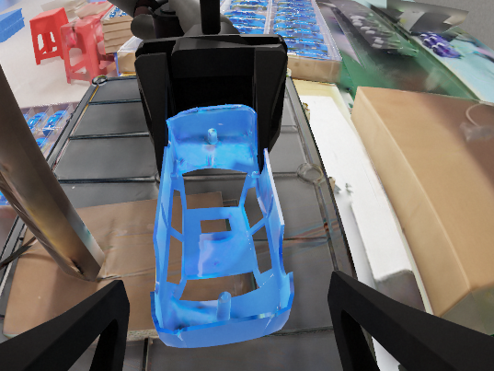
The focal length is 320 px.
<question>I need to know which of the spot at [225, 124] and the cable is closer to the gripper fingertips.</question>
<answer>spot at [225, 124]</answer>
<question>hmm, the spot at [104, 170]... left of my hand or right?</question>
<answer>left</answer>
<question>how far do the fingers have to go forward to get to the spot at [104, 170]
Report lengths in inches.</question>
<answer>6.8</answer>
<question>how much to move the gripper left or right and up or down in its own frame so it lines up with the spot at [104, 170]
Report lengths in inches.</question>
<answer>left 4.2, down 0.7</answer>
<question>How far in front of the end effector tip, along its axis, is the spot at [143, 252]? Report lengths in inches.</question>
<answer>3.1</answer>
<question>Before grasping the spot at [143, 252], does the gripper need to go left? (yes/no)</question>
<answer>Yes.</answer>
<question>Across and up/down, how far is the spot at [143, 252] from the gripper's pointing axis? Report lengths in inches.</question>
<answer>left 2.1, down 1.5</answer>
